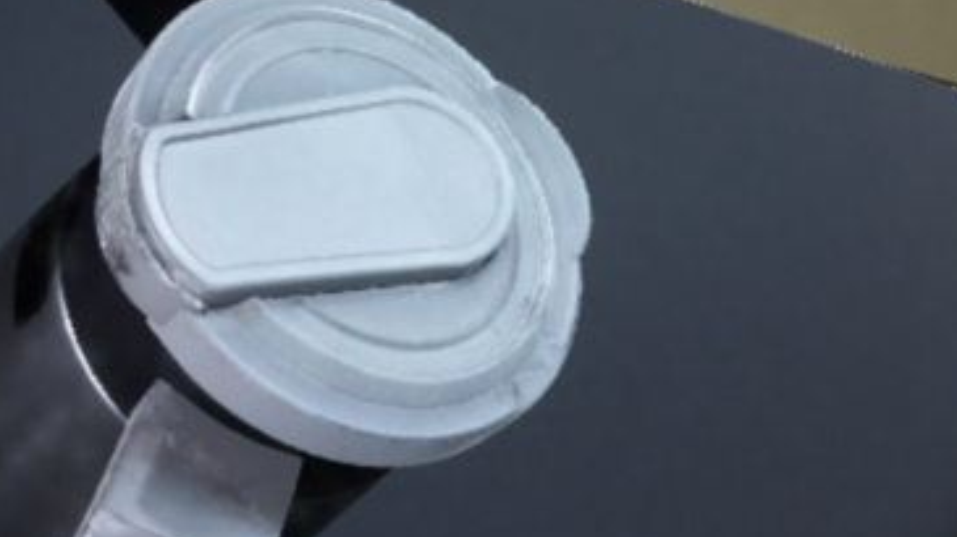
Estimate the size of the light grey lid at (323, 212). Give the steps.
Actual size ≈ 8.5 cm
Edges: (134, 70), (550, 382)
Apparent size = sqrt((550 - 134)^2 + (382 - 70)^2) = 520 px
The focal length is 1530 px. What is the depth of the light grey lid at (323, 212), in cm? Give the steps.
Distance from the camera = focal length * actual size / apparent size = 1530 * 8.5 / 520 = 25.0 cm
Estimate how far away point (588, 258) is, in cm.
62.2
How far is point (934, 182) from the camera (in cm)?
79.0
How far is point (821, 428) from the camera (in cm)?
64.7
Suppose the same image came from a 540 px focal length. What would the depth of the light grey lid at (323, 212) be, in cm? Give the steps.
Distance from the camera = focal length * actual size / apparent size = 540 * 8.5 / 520 = 8.8 cm
